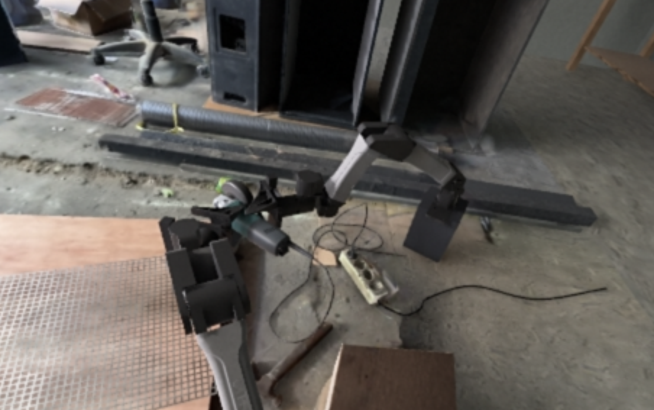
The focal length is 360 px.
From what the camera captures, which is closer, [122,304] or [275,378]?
[275,378]

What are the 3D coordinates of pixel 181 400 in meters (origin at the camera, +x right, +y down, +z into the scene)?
(-0.303, 0.411, 0.735)

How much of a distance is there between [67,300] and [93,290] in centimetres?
5.5

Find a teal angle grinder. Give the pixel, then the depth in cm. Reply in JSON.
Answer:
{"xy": [277, 236], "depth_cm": 84.5}

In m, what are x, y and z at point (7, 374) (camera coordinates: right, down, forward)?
(-0.651, 0.349, 0.740)

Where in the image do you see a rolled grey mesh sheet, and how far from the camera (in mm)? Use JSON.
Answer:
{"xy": [222, 123], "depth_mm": 1527}

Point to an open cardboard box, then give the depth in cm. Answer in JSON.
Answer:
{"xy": [80, 10], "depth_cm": 211.3}

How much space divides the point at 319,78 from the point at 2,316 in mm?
1807

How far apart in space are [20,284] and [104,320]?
242 millimetres

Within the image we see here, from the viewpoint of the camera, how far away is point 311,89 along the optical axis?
205.2 centimetres

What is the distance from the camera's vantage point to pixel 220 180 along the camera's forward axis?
1.332 metres

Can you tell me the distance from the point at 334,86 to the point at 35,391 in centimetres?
187.6

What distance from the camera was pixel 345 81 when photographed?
7.225 ft

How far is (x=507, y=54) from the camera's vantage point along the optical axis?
1.628m

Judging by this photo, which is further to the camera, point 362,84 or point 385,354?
point 362,84

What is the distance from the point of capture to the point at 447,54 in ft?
6.583

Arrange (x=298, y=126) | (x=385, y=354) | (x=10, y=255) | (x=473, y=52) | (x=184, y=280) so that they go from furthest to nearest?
1. (x=473, y=52)
2. (x=298, y=126)
3. (x=10, y=255)
4. (x=385, y=354)
5. (x=184, y=280)

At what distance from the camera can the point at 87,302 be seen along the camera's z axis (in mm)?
886

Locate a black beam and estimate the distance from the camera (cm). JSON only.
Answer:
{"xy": [115, 147], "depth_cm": 133.8}

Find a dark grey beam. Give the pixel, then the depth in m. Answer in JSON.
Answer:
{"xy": [159, 136], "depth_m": 1.419}

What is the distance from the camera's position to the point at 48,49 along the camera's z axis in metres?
1.966

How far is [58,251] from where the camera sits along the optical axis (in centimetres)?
99.1
